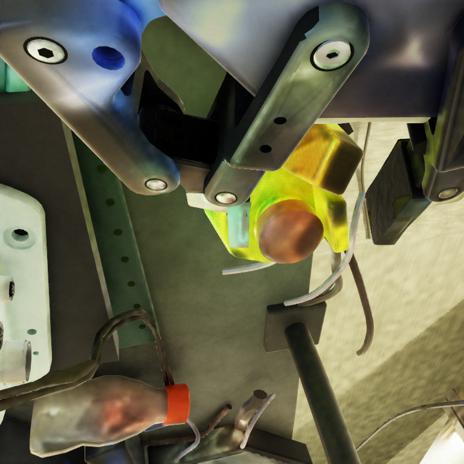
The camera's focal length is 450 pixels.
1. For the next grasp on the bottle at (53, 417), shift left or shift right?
left
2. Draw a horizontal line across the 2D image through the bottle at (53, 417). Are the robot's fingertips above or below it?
above
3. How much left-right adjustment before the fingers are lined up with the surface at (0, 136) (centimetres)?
left 13.6
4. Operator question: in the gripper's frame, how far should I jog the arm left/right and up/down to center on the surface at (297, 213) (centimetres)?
right 0.7, then up 3.3
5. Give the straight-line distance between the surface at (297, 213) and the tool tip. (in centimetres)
6.7
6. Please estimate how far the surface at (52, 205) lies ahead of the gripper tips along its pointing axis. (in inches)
2.5
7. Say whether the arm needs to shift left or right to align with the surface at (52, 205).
left
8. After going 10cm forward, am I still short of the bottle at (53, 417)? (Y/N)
Y
